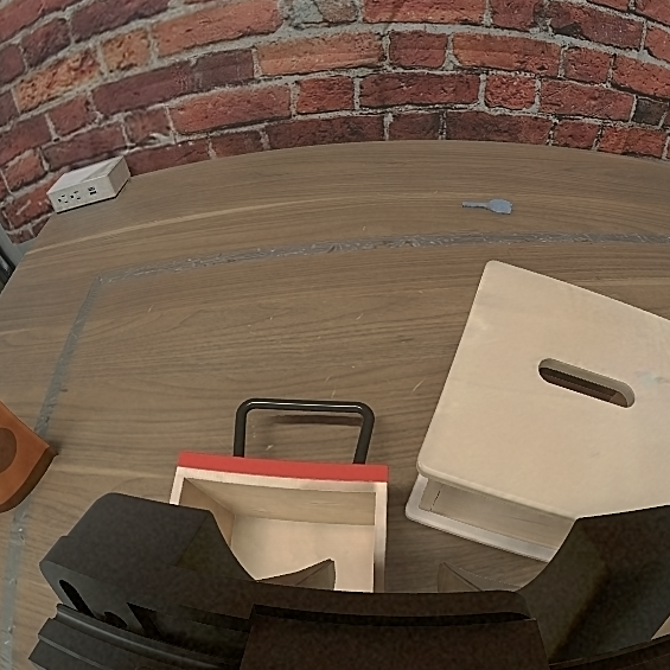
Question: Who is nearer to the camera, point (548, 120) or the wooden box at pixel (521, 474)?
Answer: the wooden box at pixel (521, 474)

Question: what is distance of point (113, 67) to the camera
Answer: around 47.5 cm

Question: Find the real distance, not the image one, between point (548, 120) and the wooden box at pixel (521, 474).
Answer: around 63.6 cm

